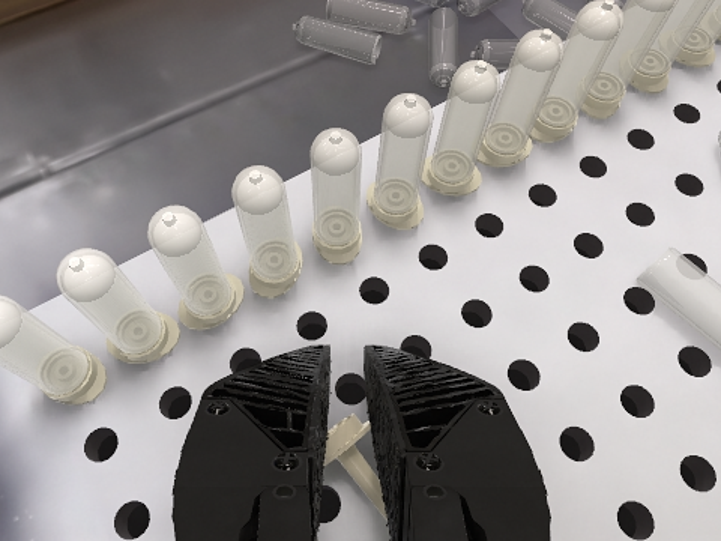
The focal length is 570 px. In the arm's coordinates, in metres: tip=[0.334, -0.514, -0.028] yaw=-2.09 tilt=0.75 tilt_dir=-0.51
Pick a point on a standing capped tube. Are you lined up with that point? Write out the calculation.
Standing capped tube: at (529, 75)
Where the gripper would land, going straight down: (346, 365)
Gap right in the picture: about 0.057 m
Gap up in the picture: about 0.078 m
Picture right, in the arm's axes = (cos(yaw), sin(yaw)) = (cos(-2.09), sin(-2.09)) = (-0.496, -0.868)
Picture up, in the arm's axes = (-sin(yaw), cos(yaw)) = (0.868, -0.496)
Move = gap right * picture right + gap up * picture up = 0.057 * (-0.496, -0.868) + 0.078 * (0.868, -0.496) = (0.039, -0.088) m
Goal = tip + move = (0.334, -0.514) + (0.039, -0.088) = (0.373, -0.602) m
Length of the move = sqrt(0.039^2 + (-0.088)^2) = 0.096 m
Lined up (within 0.02 m)? 0.096 >= 0.02, so no
